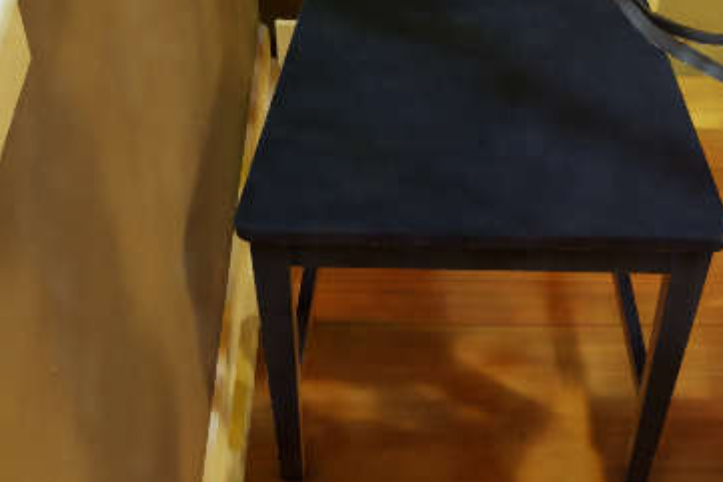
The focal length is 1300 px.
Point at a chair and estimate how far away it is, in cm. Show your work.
Location: (435, 117)
Edge pixels: (238, 204), (706, 273)
Span in pixels = √((706 − 238)² + (273 − 204)²) = 473 px
Actual span ≈ 48.2 cm
Depth = focal length × actual span / span in pixels = 1300 × 48.2 / 473 = 132.5 cm
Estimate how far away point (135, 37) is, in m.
1.103
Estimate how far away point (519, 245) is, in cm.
128.7
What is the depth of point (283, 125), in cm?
136.5
